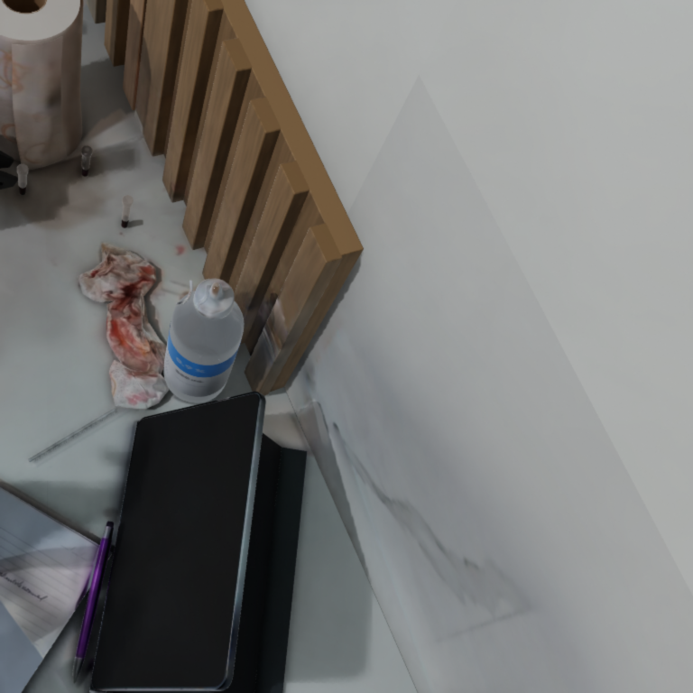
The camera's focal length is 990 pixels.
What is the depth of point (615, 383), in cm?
55.0
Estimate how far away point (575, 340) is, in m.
0.572
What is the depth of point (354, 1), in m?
0.685
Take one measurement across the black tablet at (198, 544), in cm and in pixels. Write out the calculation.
True size ≈ 18.0 cm
Edges: (116, 536), (296, 554)
Size in the image = √((296 − 116)² + (554 − 536)²) = 181 px
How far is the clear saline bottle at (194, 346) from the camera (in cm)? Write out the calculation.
True size ≈ 6.7 cm
Edges: (167, 339), (235, 358)
Size in the image = √((235 − 167)² + (358 − 339)²) = 71 px
Distance from the camera = focal length × true size ÷ size in the image = 990 × 6.7 ÷ 71 = 93.4 cm
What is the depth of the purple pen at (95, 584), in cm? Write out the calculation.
True size ≈ 14.8 cm
Edges: (74, 682), (110, 521)
Size in the image = √((110 − 74)² + (682 − 521)²) = 165 px
Distance from the camera = focal length × true size ÷ size in the image = 990 × 14.8 ÷ 165 = 88.8 cm
